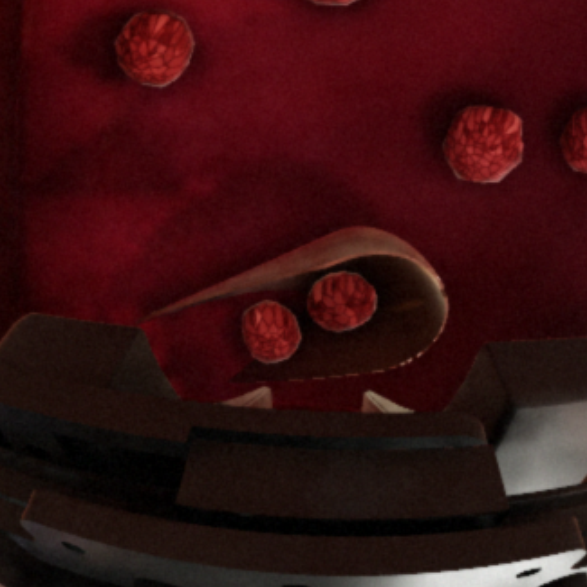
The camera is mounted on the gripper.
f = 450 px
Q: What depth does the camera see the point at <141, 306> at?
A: It's 19.8cm away.
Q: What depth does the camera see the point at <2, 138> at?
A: It's 14.0cm away.
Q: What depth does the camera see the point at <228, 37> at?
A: It's 13.0cm away.
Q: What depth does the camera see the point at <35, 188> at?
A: It's 16.2cm away.
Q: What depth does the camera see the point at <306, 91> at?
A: It's 14.3cm away.
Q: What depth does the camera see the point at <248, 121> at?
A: It's 15.2cm away.
